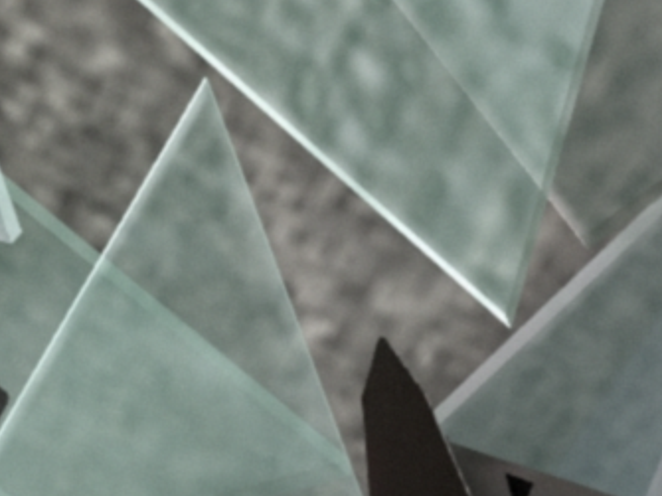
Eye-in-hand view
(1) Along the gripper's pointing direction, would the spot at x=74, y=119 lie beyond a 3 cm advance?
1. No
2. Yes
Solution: 1. No
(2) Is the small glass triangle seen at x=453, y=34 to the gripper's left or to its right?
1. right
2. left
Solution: 1. right
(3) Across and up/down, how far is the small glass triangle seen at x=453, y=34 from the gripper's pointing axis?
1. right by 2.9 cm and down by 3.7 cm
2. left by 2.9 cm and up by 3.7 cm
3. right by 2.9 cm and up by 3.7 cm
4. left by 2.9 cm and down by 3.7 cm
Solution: 3. right by 2.9 cm and up by 3.7 cm
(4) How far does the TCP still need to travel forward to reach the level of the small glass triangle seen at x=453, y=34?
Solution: 0.6 cm.
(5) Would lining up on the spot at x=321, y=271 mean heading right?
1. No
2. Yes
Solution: 2. Yes
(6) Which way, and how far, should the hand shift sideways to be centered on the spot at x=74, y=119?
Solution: Left by 1.3 cm.
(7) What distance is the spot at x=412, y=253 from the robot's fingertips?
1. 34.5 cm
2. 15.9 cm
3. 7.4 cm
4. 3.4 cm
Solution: 4. 3.4 cm
